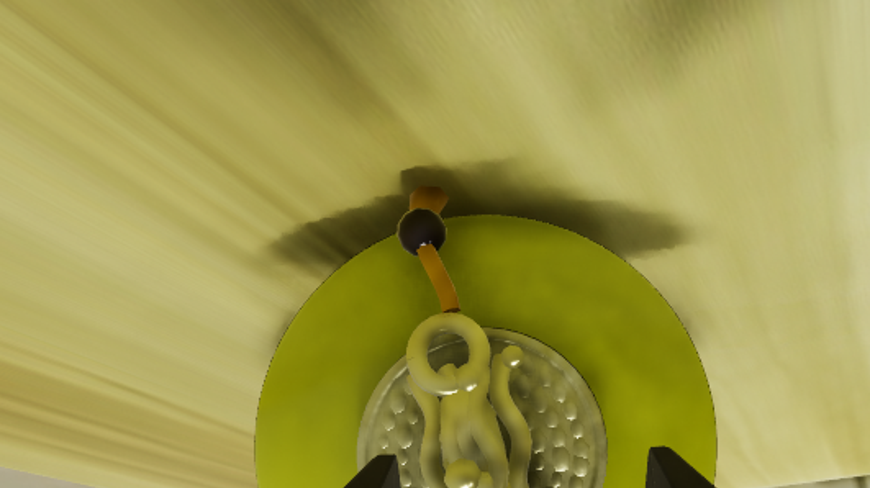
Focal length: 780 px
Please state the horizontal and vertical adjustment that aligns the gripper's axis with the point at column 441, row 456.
left 1.5 cm, down 1.7 cm
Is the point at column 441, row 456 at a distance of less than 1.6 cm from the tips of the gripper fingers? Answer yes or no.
no
